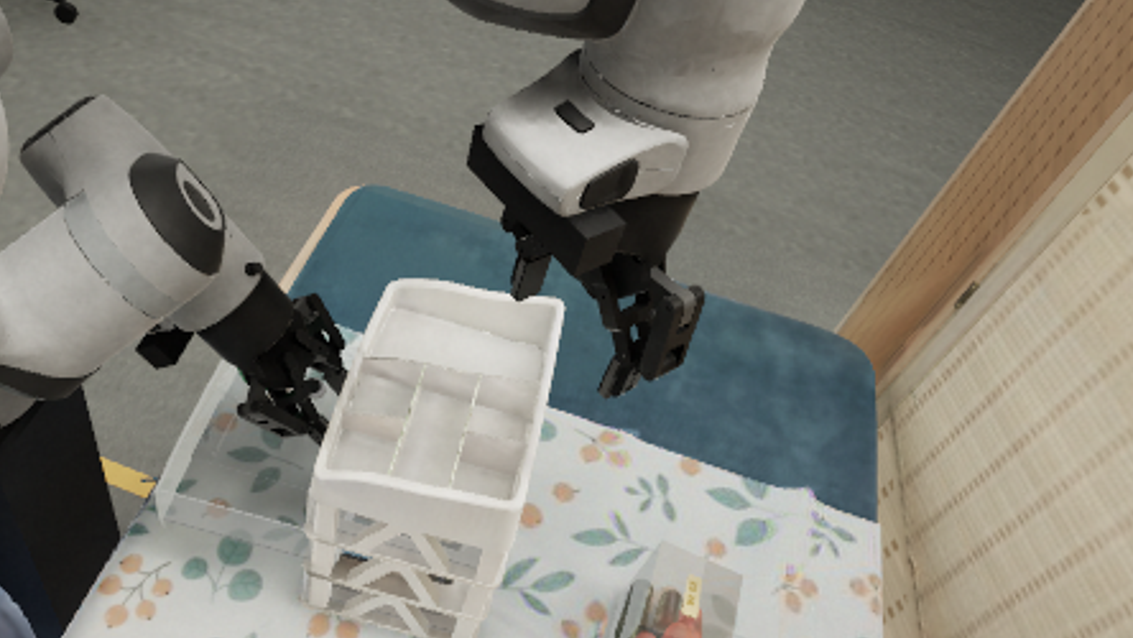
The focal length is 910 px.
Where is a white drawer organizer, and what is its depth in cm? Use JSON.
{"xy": [429, 373], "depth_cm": 73.2}
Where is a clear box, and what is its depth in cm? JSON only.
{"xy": [662, 613], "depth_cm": 74.0}
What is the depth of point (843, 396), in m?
1.102
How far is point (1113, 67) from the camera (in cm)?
100.2
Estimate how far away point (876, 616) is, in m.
0.908
